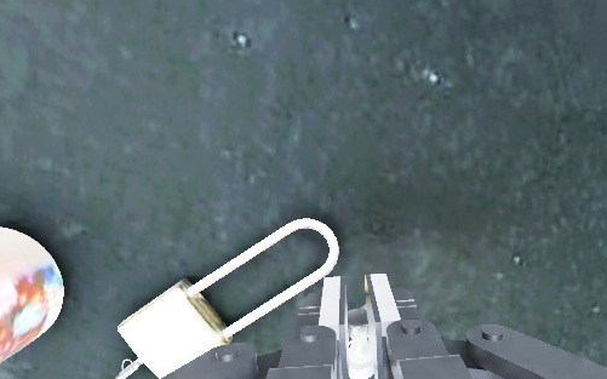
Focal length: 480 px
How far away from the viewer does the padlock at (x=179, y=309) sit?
22.5 centimetres, roughly.
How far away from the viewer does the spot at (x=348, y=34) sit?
20.8 centimetres, roughly.
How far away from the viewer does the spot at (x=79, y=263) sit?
24.0 centimetres, roughly.
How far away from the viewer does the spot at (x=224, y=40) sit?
21.4 centimetres, roughly.
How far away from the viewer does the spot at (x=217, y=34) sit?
21.4 centimetres, roughly.
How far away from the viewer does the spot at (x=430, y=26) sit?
20.3 centimetres, roughly.
